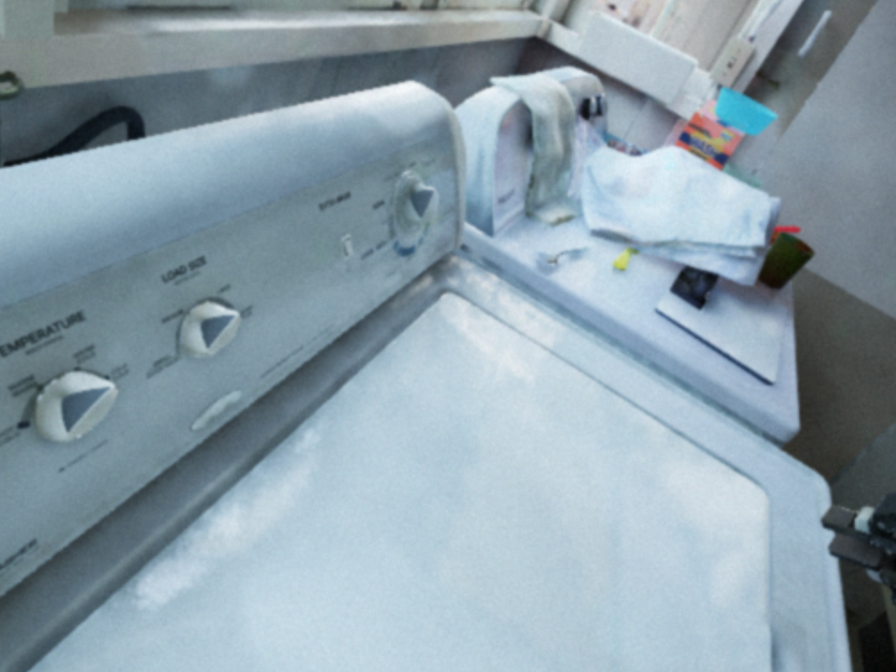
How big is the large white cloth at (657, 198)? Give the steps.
True size: about 34.3 cm
Edges: (582, 174), (772, 235)
Size in pixels = sqrt((772 - 582)^2 + (235 - 174)^2) = 200 px
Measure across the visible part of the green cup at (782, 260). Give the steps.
True size: about 11.6 cm
Edges: (763, 283), (800, 240)
Size in pixels = sqrt((800 - 763)^2 + (283 - 240)^2) = 57 px
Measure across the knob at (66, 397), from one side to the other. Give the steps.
True size: about 3.3 cm
Edges: (50, 381), (94, 426)
Size in pixels = sqrt((94 - 50)^2 + (426 - 381)^2) = 63 px
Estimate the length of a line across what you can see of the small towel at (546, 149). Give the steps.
True size: about 25.5 cm
Edges: (527, 75), (566, 222)
Size in pixels = sqrt((566 - 527)^2 + (222 - 75)^2) = 152 px
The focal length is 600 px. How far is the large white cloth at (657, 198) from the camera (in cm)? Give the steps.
Depth = focal length * true size / size in pixels = 600 * 34.3 / 200 = 102.9 cm
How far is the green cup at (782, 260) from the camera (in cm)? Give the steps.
Depth = focal length * true size / size in pixels = 600 * 11.6 / 57 = 122.1 cm
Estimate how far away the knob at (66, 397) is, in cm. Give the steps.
Depth = focal length * true size / size in pixels = 600 * 3.3 / 63 = 31.4 cm
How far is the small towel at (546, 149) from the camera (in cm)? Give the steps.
Depth = focal length * true size / size in pixels = 600 * 25.5 / 152 = 100.7 cm
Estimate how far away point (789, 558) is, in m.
0.613
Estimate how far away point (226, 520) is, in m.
0.418
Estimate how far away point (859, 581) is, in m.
1.826
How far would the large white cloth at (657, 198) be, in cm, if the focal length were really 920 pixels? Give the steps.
Depth = focal length * true size / size in pixels = 920 * 34.3 / 200 = 157.8 cm
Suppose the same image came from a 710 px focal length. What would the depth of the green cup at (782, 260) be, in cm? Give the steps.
Depth = focal length * true size / size in pixels = 710 * 11.6 / 57 = 144.5 cm
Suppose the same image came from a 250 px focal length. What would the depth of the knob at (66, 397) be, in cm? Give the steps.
Depth = focal length * true size / size in pixels = 250 * 3.3 / 63 = 13.1 cm
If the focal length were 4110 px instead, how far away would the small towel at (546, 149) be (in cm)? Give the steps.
Depth = focal length * true size / size in pixels = 4110 * 25.5 / 152 = 689.5 cm
